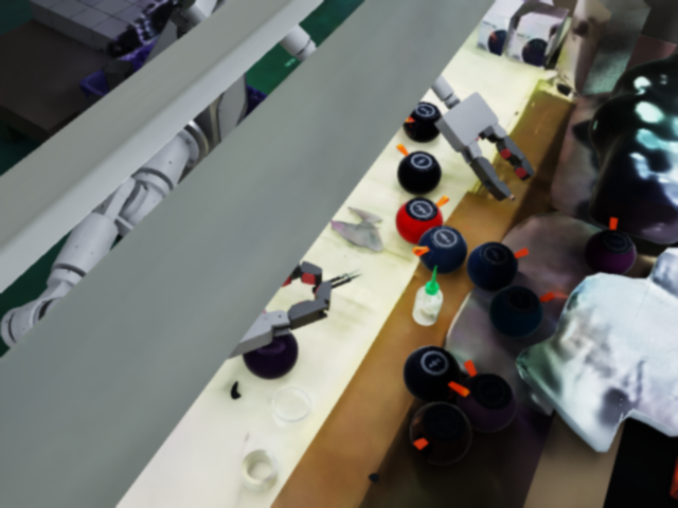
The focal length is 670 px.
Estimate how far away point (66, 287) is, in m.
1.150
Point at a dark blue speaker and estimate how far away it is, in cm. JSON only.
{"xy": [484, 262], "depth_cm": 172.2}
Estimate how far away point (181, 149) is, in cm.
143.5
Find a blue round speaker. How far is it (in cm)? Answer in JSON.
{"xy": [429, 250], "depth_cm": 175.9}
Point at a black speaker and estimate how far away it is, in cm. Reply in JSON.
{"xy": [433, 436], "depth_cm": 140.1}
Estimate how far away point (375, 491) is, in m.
1.419
